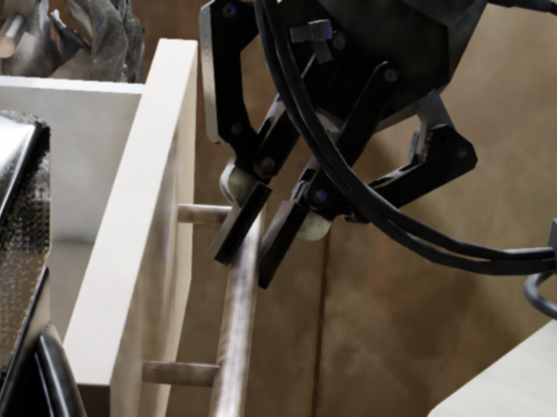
Q1. camera to the surface at [449, 414] distance pls
No need to be exact. Don't use digits.
A1. fifty-three centimetres

Q2. Which one's further back, the surface at [222, 299] or the surface at [147, 391]?
A2. the surface at [222, 299]

Q3. Distance of the surface at [111, 316] from the lens? No need to be exact. Don't use digits.
A3. fifty-three centimetres

